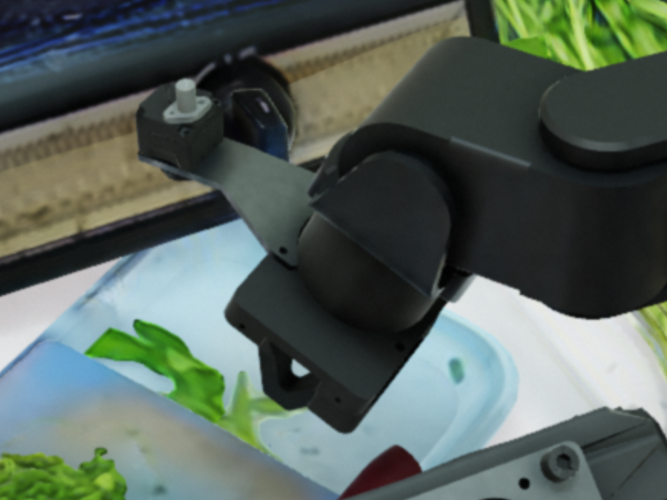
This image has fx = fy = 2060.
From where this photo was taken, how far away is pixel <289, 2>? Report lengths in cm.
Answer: 93.3cm.
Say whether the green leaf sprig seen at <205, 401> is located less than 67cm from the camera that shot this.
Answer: No.
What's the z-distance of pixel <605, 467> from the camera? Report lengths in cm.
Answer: 41.9cm.
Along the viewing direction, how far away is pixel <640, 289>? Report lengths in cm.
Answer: 70.2cm.
